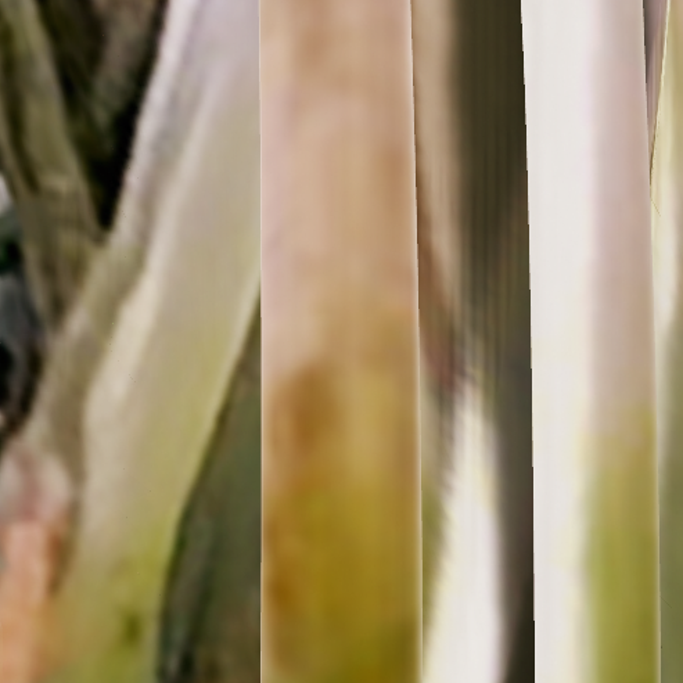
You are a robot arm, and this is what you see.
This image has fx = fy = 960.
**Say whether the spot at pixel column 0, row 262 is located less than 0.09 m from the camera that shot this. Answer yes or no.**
no

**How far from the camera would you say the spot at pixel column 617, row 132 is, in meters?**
0.15

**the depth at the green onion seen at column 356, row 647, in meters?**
0.10

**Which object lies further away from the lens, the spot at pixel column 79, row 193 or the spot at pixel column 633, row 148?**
spot at pixel column 79, row 193

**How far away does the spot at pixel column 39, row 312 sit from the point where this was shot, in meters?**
0.20

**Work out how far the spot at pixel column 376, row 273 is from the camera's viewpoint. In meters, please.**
0.11

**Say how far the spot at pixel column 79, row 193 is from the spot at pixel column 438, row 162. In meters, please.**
0.07

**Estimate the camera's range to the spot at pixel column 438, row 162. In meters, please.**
0.19

